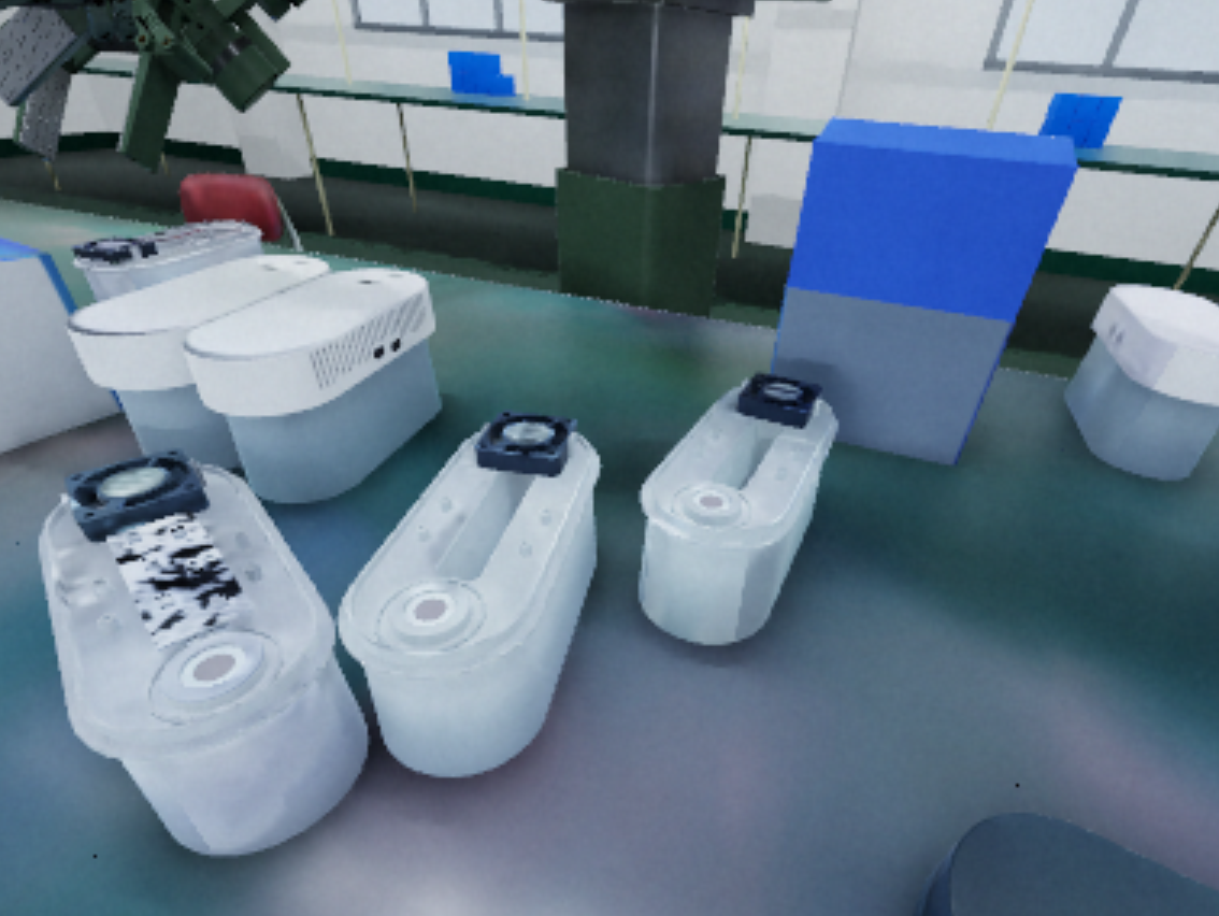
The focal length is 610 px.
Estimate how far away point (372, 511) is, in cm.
34.7
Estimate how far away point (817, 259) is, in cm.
37.9
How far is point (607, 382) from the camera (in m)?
0.502
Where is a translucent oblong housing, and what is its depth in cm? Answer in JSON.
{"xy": [172, 637], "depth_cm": 18.1}
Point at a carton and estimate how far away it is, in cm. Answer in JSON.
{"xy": [891, 366], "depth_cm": 39.9}
